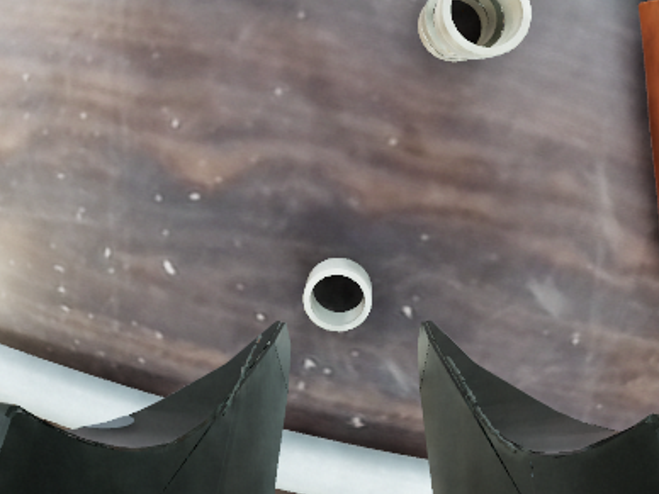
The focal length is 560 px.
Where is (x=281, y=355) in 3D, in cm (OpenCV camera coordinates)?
(-1.2, 2.6, 13.3)

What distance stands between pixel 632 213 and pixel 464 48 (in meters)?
0.092

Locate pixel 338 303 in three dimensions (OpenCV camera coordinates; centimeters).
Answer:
(0.3, 1.8, 18.3)

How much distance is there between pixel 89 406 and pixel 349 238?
10.9 centimetres

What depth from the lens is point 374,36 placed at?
0.157 metres

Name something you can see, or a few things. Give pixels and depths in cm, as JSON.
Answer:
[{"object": "pipe ring", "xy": [318, 314], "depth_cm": 17.6}]

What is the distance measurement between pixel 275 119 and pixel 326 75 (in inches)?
0.81

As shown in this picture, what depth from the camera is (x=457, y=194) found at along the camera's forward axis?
0.170 meters

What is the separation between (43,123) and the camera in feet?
0.562

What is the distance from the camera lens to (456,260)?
6.94 inches

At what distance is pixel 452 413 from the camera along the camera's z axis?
3.80 inches

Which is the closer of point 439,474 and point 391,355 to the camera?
point 439,474

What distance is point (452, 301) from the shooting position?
0.592ft

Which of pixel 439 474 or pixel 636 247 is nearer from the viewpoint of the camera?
pixel 439 474

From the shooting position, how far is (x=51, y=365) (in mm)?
188

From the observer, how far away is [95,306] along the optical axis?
0.624ft

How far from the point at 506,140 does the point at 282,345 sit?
3.61 inches
